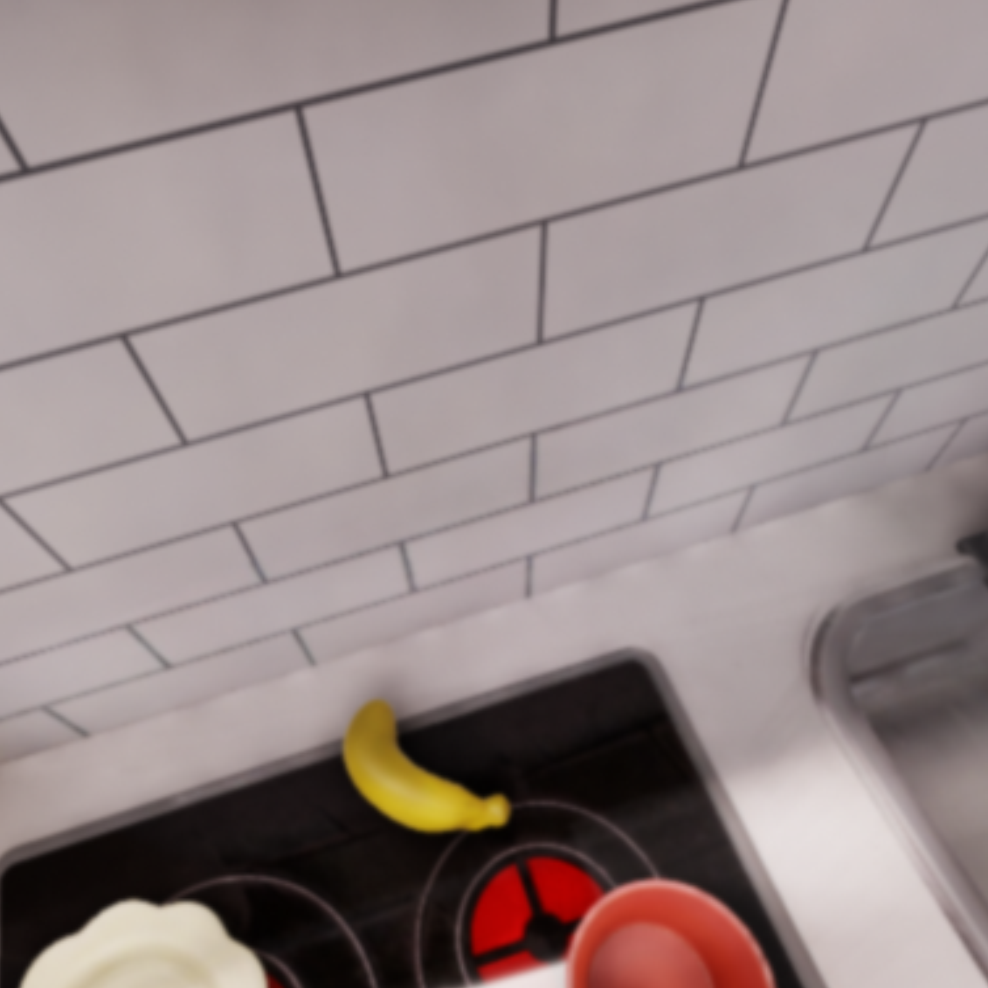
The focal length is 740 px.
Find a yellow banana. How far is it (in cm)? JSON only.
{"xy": [402, 784], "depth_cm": 26.4}
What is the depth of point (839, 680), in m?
0.290
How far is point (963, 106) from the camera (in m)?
0.179
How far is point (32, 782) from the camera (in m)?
0.302
